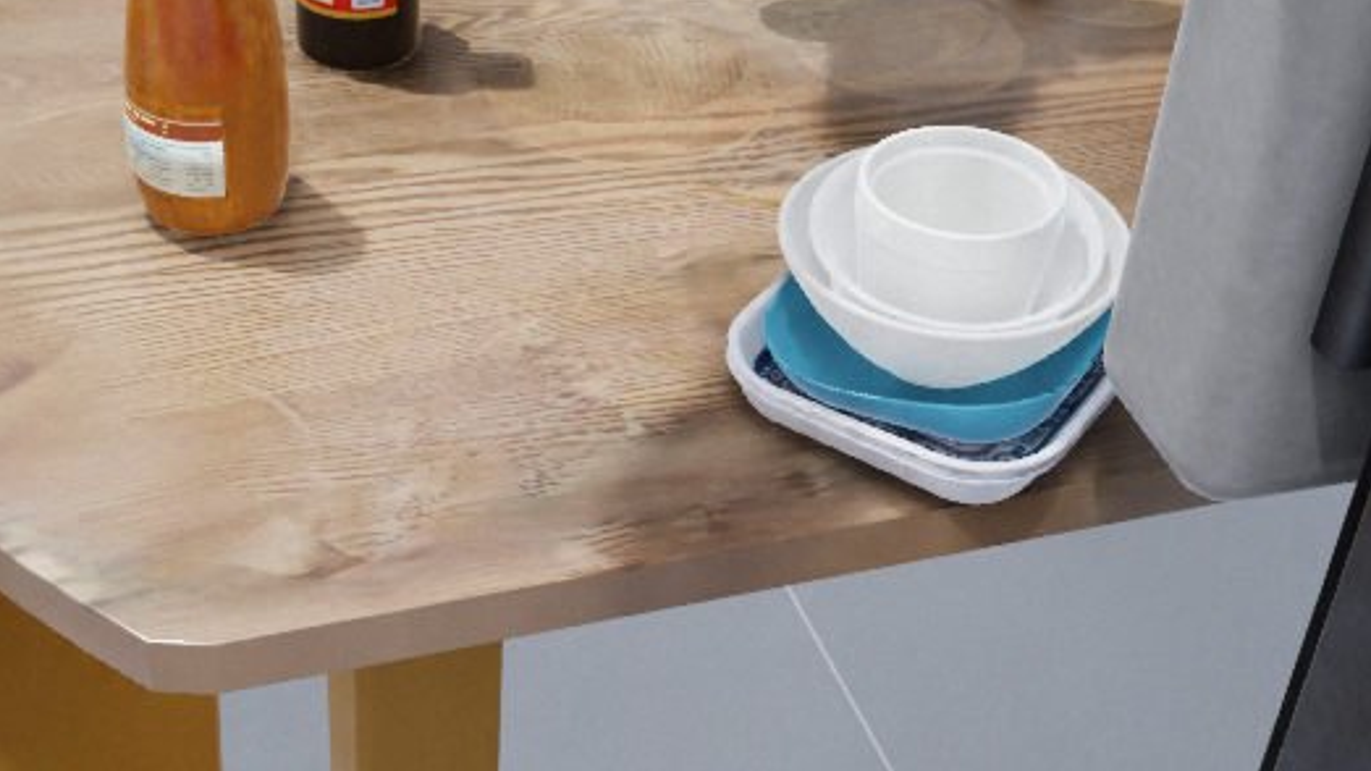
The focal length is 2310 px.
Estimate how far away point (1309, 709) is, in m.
0.82
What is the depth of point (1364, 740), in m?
0.79
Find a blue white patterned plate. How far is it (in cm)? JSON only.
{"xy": [819, 426], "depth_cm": 93.1}
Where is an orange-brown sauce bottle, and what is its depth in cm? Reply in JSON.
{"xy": [205, 161], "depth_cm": 103.6}
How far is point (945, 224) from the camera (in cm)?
98.3
